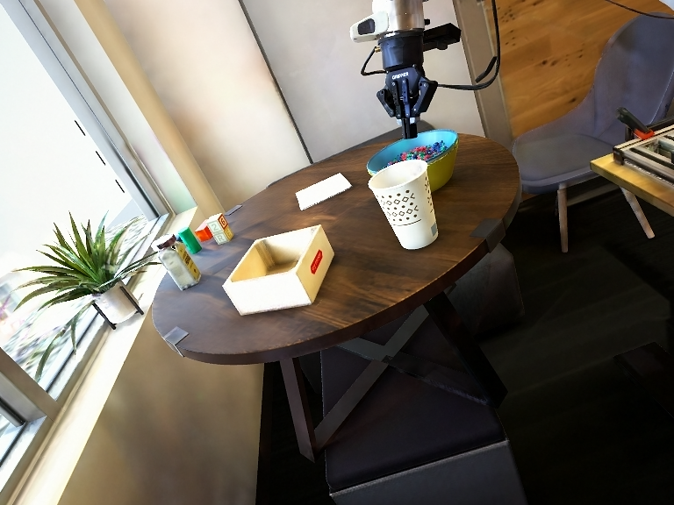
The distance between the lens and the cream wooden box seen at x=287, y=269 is 75.7 cm.
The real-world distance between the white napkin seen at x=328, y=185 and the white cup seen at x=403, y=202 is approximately 45.5 cm.
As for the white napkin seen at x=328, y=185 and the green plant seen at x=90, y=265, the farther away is the green plant.
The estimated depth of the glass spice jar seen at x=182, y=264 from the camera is 84.4 cm.
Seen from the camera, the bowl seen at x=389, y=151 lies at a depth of 89.3 cm.
